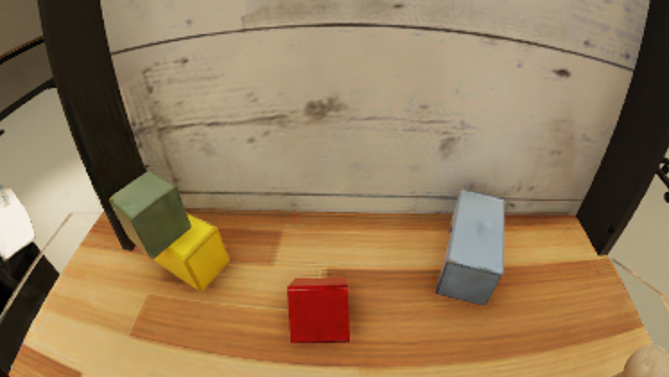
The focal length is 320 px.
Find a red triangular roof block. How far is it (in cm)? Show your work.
Position in the image: (330, 324)
Endpoints: (288, 312), (347, 309)
Apparent size = sqrt((347 - 288)^2 + (312 - 309)^2) = 59 px
Actual size ≈ 2.8 cm
Depth = focal length * actual size / apparent size = 320 * 2.8 / 59 = 15.2 cm
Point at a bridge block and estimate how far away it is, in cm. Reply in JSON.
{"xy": [465, 264], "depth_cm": 14.6}
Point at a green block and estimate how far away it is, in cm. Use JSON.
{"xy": [155, 201], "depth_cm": 13.6}
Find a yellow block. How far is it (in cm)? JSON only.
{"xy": [203, 245], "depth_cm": 15.7}
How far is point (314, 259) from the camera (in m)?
0.187
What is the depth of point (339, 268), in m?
0.182
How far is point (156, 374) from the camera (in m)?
0.124
